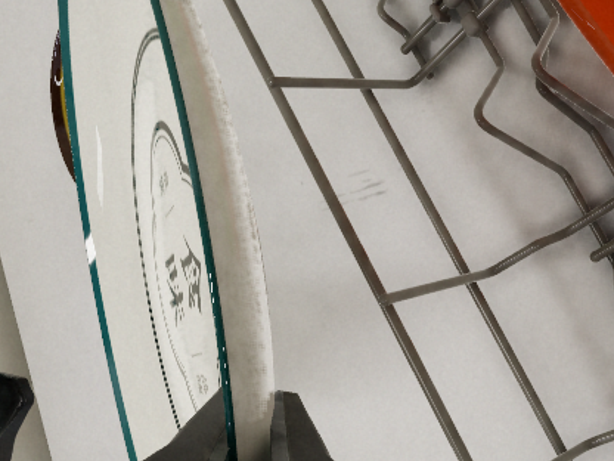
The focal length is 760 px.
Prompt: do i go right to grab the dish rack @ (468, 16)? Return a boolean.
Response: True

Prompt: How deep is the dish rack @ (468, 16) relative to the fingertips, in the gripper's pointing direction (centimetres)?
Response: Approx. 23.5 centimetres.

